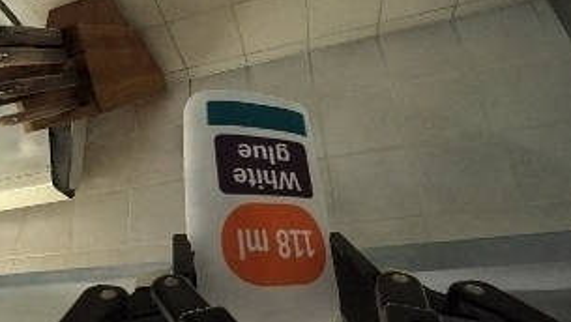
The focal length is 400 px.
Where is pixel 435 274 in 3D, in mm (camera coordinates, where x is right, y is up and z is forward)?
(90, -77, 295)

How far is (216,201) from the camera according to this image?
0.147m

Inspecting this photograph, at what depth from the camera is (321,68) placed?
0.746 meters

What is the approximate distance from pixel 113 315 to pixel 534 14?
0.809 m

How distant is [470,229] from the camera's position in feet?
1.939

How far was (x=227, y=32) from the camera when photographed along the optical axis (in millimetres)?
696

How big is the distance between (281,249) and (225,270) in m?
0.023

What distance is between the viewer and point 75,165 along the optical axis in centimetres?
63.0

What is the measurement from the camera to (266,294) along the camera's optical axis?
135mm

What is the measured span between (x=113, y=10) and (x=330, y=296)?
578mm

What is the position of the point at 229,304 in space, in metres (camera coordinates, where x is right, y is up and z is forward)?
(-0.020, -0.048, 0.129)

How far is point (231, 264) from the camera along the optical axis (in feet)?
0.446

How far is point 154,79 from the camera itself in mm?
688

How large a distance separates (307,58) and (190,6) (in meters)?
0.230

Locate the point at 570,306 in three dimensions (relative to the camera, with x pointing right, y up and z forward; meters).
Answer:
(0.237, -0.133, 0.429)

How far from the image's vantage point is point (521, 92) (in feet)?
2.251
